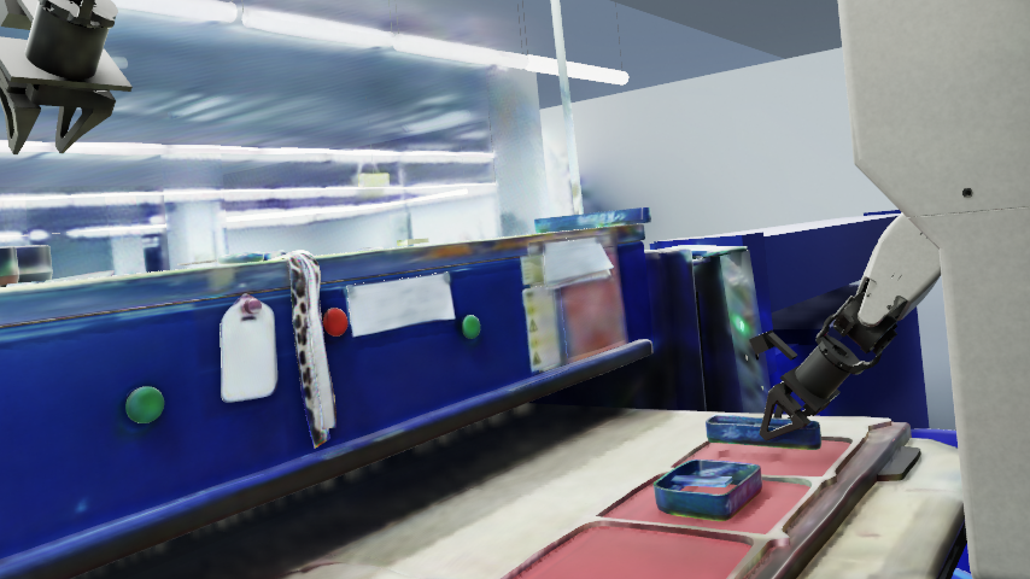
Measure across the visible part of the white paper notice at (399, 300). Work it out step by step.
Actual size ≈ 6.5 cm
Edge pixels: (396, 278), (403, 326)
Apparent size = √((403 - 396)² + (326 - 278)²) = 49 px
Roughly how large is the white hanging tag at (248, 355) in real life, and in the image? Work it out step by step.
Actual size ≈ 11.3 cm
Edge pixels: (247, 294), (249, 399)
Apparent size = √((249 - 247)² + (399 - 294)²) = 105 px
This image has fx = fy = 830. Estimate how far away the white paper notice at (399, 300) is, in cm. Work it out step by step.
Distance = focal length × actual size / apparent size = 830 × 6.5 / 49 = 110.1 cm
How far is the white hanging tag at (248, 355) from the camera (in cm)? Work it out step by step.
Distance = focal length × actual size / apparent size = 830 × 11.3 / 105 = 89.3 cm
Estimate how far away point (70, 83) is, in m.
0.741
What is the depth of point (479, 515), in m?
1.064
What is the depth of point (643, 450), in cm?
129.4
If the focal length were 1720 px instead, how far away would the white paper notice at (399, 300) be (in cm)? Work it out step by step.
Distance = focal length × actual size / apparent size = 1720 × 6.5 / 49 = 228.2 cm
